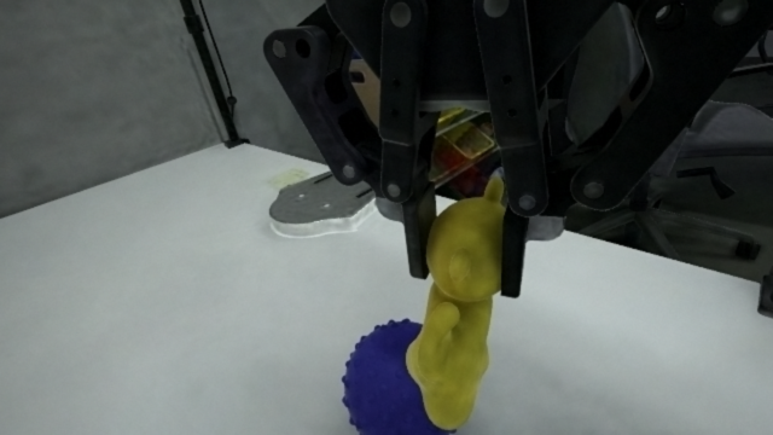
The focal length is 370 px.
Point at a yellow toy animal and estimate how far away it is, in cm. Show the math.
Location: (455, 242)
Opposite edges: (434, 425), (478, 197)
Size in pixels = √((478 - 434)² + (425 - 197)²) = 232 px
Real size ≈ 9.1 cm
Depth = focal length · real size / size in pixels = 370 · 9.1 / 232 = 14.5 cm
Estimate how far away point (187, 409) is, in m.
0.32
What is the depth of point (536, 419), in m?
0.27
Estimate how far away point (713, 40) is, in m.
0.08
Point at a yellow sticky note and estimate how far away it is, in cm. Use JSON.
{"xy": [291, 174], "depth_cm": 75.5}
